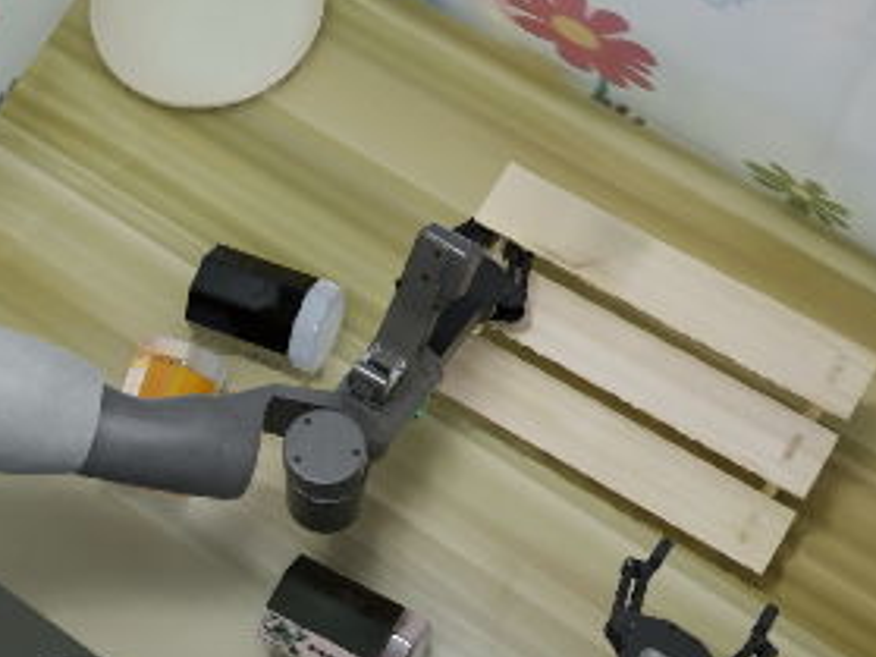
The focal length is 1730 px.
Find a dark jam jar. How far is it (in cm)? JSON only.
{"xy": [302, 623], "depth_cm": 127.5}
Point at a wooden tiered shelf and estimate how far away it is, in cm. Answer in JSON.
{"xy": [711, 300], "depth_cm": 125.4}
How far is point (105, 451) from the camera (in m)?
1.122
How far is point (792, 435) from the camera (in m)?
1.256
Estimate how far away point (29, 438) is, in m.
1.098
